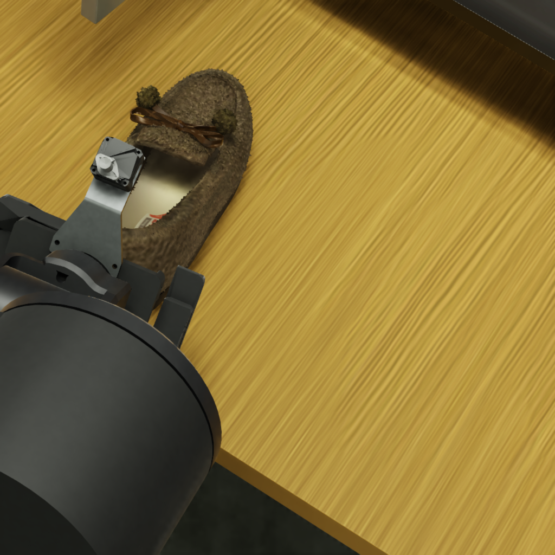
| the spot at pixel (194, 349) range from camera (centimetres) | 106.7 |
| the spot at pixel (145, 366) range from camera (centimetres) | 59.0 |
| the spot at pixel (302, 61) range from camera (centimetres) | 125.3 |
